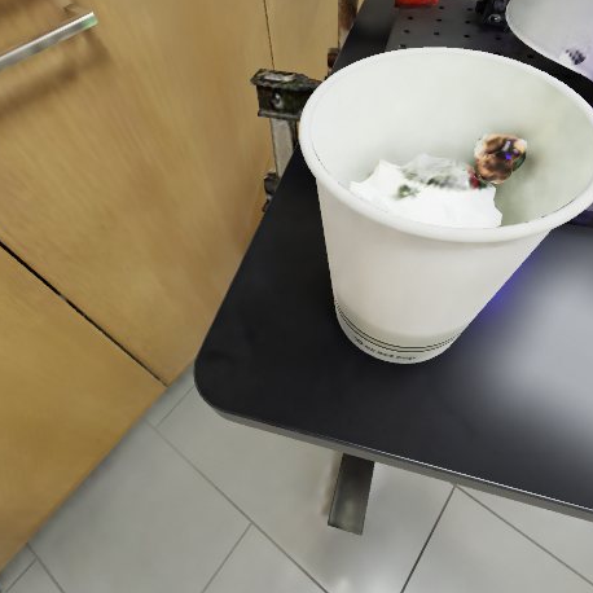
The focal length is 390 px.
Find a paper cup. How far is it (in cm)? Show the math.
Pixel: (377, 277)
Edges: (330, 271), (532, 67)
Size in pixels = sqrt((532 - 330)**2 + (271 - 67)**2) = 287 px
Real size ~ 9.6 cm
Distance = focal length * real size / size in pixels = 390 * 9.6 / 287 = 13.0 cm
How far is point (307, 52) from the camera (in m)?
0.678
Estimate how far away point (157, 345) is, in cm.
74.0
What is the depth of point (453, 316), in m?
0.141
